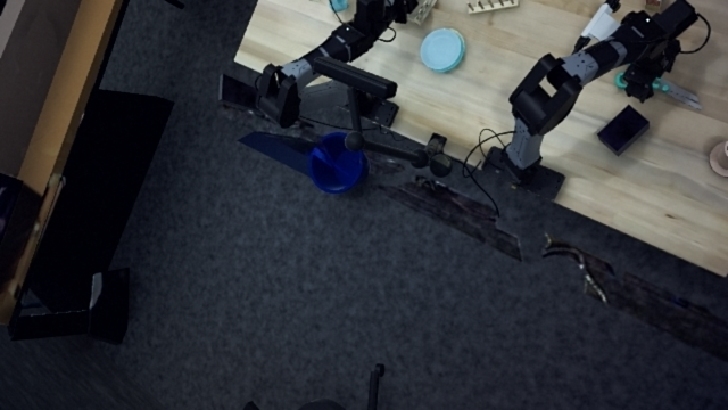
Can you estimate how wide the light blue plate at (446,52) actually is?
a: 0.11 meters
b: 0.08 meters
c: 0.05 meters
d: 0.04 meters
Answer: a
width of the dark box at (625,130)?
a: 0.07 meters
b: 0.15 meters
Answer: a
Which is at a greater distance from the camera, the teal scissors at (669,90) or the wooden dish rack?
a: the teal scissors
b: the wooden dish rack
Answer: b
